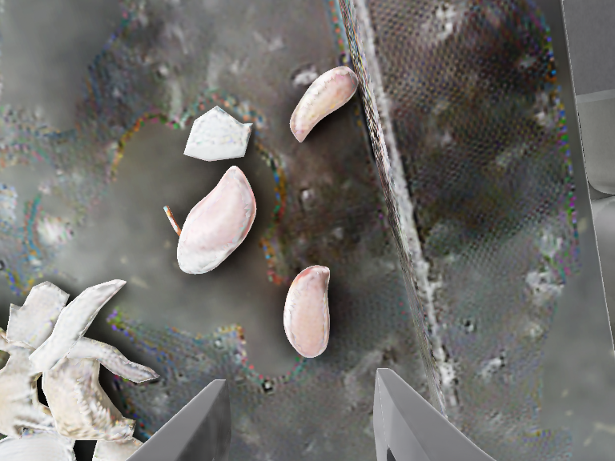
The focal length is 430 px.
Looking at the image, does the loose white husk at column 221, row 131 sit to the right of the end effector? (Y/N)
N
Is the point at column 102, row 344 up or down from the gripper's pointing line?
down
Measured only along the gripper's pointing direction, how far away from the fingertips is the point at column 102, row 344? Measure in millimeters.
41 millimeters
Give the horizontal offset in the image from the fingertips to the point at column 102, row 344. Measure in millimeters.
64 millimeters left
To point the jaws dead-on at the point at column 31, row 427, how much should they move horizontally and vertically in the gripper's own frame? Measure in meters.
0.088 meters left, then 0.044 meters down
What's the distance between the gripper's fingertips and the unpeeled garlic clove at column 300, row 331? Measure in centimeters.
3.6 centimeters
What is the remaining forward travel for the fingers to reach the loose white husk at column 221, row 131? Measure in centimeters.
5.4 centimeters
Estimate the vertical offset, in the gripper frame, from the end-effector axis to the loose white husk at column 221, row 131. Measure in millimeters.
48 millimeters up
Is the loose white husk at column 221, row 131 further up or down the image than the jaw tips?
up
